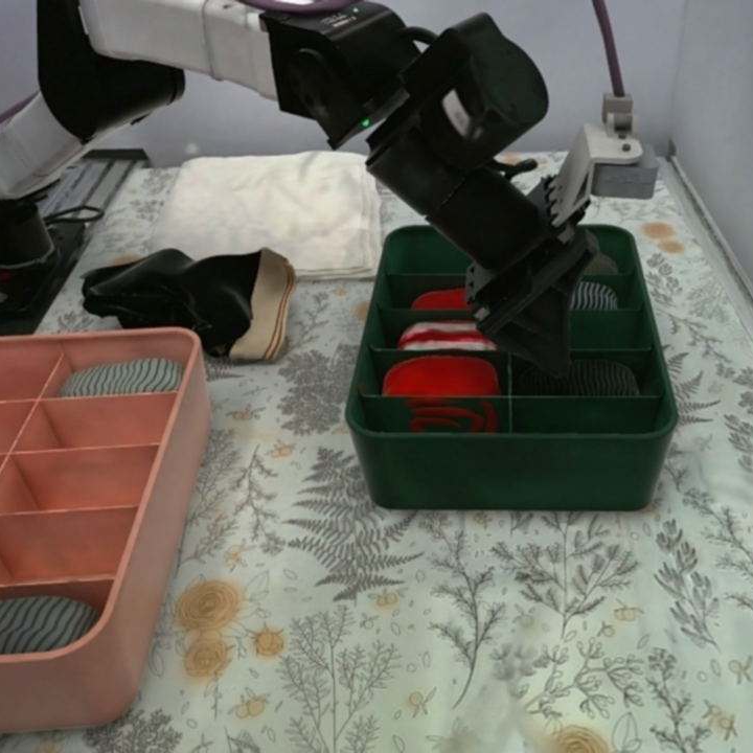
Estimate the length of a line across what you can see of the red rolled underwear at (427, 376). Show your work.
Physical size ≈ 9.0 cm
Opposite edges: (386, 376), (496, 376)
Apparent size = 496 − 386 = 110 px
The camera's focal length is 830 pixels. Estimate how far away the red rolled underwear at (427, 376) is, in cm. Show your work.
Depth = focal length × physical size / apparent size = 830 × 9.0 / 110 = 67.9 cm
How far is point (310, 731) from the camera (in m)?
0.495
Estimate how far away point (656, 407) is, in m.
0.633
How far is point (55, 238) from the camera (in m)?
0.954
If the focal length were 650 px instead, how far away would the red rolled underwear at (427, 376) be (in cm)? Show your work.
Depth = focal length × physical size / apparent size = 650 × 9.0 / 110 = 53.2 cm
